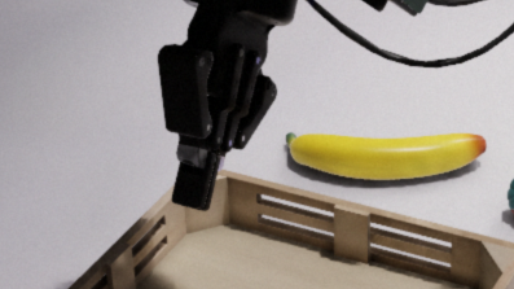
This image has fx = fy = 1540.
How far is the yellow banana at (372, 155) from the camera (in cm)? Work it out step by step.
Actual span ≈ 16.5 cm
Edge pixels: (292, 155), (477, 157)
Span in pixels = √((477 − 292)² + (157 − 155)²) = 185 px
Distance from the camera = focal length × actual span ÷ span in pixels = 1540 × 16.5 ÷ 185 = 137.4 cm
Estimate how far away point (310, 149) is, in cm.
137.2
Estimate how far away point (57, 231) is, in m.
1.338
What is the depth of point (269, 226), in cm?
130.1
